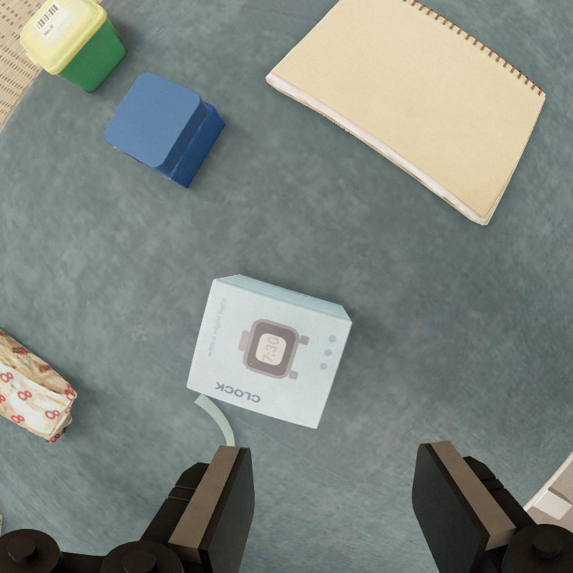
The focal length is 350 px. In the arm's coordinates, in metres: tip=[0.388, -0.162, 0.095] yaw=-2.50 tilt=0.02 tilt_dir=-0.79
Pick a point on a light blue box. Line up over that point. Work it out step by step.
Light blue box: at (276, 327)
Where the gripper would land: (323, 357)
Error right in the picture ≈ -0.026 m
Error up in the picture ≈ 0.017 m
Picture right, in the arm's axes = (cos(yaw), sin(yaw)) = (cos(-2.50), sin(-2.50)) = (-0.801, -0.598)
Picture up, in the arm's axes = (-sin(yaw), cos(yaw)) = (0.598, -0.801)
Move = error right × picture right + error up × picture up = -0.026 × (-0.801, -0.598) + 0.017 × (0.598, -0.801) = (0.031, 0.002) m
New position = tip + move = (0.388, -0.162) + (0.031, 0.002) = (0.419, -0.160) m
Distance to move = √(0.031² + 0.002²) = 0.031 m
Lined up before moving (within 0.02 m)? 0.031 ≥ 0.02, so no
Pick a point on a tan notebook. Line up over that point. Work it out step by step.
Tan notebook: at (446, 134)
Where the gripper would land: (323, 357)
Error right in the picture ≈ 0.101 m
Error up in the picture ≈ 0.153 m
Picture right, in the arm's axes = (cos(yaw), sin(yaw)) = (cos(-2.50), sin(-2.50)) = (-0.801, -0.598)
Picture up, in the arm's axes = (-sin(yaw), cos(yaw)) = (0.598, -0.801)
Move = error right × picture right + error up × picture up = 0.101 × (-0.801, -0.598) + 0.153 × (0.598, -0.801) = (0.011, -0.183) m
New position = tip + move = (0.388, -0.162) + (0.011, -0.183) = (0.399, -0.345) m
Distance to move = √(0.011² + (-0.183)²) = 0.183 m
Lined up before moving (within 0.02 m)? 0.183 ≥ 0.02, so no
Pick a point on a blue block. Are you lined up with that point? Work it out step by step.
Blue block: at (141, 124)
Where the gripper would land: (323, 357)
Error right in the picture ≈ -0.123 m
Error up in the picture ≈ 0.147 m
Picture right, in the arm's axes = (cos(yaw), sin(yaw)) = (cos(-2.50), sin(-2.50)) = (-0.801, -0.598)
Picture up, in the arm's axes = (-sin(yaw), cos(yaw)) = (0.598, -0.801)
Move = error right × picture right + error up × picture up = -0.123 × (-0.801, -0.598) + 0.147 × (0.598, -0.801) = (0.186, -0.044) m
New position = tip + move = (0.388, -0.162) + (0.186, -0.044) = (0.574, -0.206) m
Distance to move = √(0.186² + (-0.044)²) = 0.191 m
Lined up (within 0.02 m)? 0.191 ≥ 0.02, so no
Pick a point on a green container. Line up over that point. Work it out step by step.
Green container: at (85, 58)
Where the gripper would land: (323, 357)
Error right in the picture ≈ -0.199 m
Error up in the picture ≈ 0.223 m
Picture right, in the arm's axes = (cos(yaw), sin(yaw)) = (cos(-2.50), sin(-2.50)) = (-0.801, -0.598)
Picture up, in the arm's axes = (-sin(yaw), cos(yaw)) = (0.598, -0.801)
Move = error right × picture right + error up × picture up = -0.199 × (-0.801, -0.598) + 0.223 × (0.598, -0.801) = (0.293, -0.060) m
New position = tip + move = (0.388, -0.162) + (0.293, -0.060) = (0.681, -0.222) m
Distance to move = √(0.293² + (-0.060)²) = 0.299 m
Lined up before moving (within 0.02 m)? 0.299 ≥ 0.02, so no
